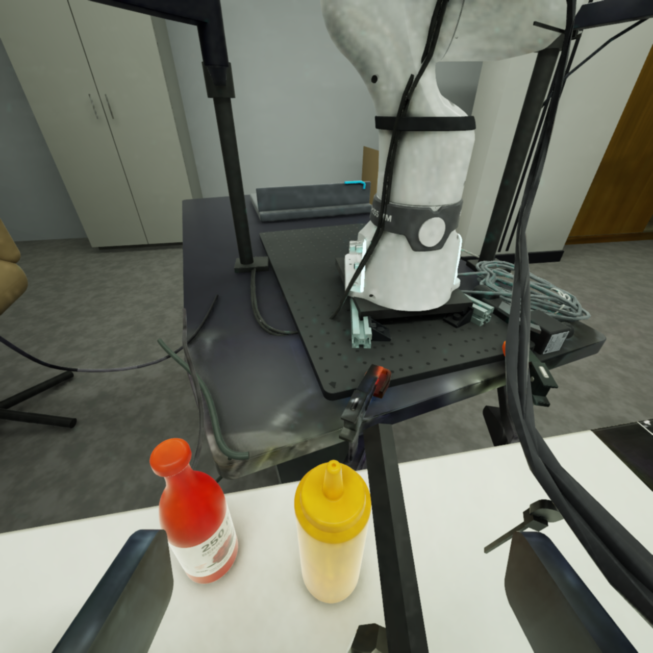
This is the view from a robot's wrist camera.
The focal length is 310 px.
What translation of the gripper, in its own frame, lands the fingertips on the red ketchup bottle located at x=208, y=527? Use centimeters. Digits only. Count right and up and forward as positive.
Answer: -6.2, -6.0, +5.1
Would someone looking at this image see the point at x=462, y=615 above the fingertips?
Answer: no
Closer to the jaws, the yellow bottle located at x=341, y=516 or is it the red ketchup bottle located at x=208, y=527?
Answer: yellow bottle
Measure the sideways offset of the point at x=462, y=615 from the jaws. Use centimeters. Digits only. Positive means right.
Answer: +7.3
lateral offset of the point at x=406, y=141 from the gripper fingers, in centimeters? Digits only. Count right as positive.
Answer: +8.5
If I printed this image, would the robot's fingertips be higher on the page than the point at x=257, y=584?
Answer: yes
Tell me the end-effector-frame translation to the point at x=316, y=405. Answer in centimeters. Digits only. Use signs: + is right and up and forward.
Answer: -1.5, -10.1, +24.7
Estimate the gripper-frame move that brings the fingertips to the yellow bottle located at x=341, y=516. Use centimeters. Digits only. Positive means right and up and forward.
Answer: +0.3, -3.4, +3.2
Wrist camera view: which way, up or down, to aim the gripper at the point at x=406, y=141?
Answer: up
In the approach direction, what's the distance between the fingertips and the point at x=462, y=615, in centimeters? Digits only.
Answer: 5.4
